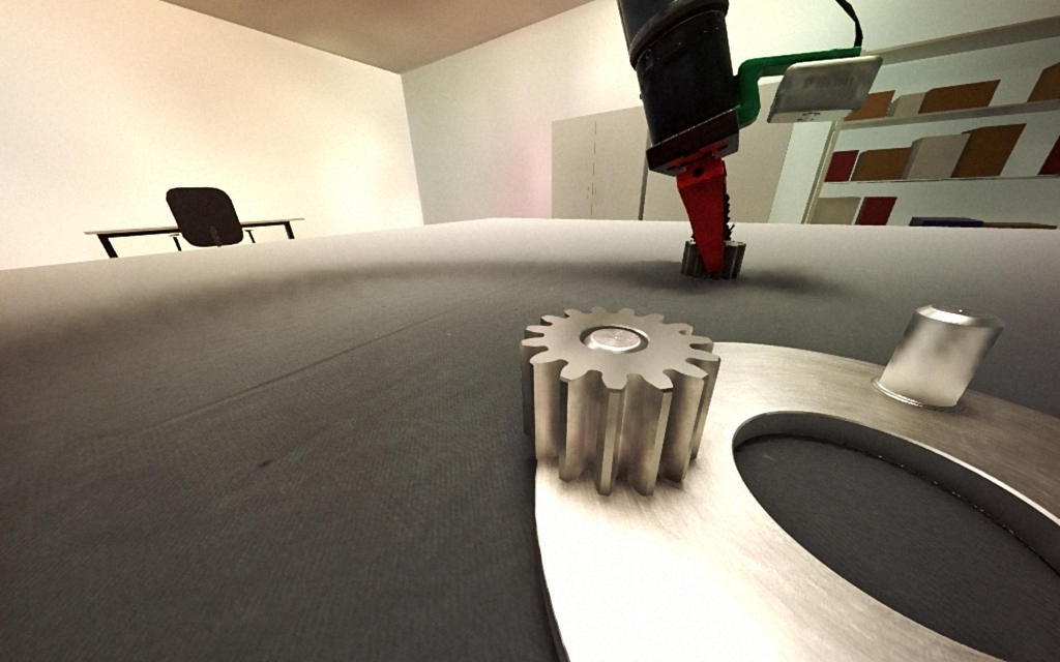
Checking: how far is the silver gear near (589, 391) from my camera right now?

60 millimetres.

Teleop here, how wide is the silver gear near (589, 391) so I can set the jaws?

41 millimetres.

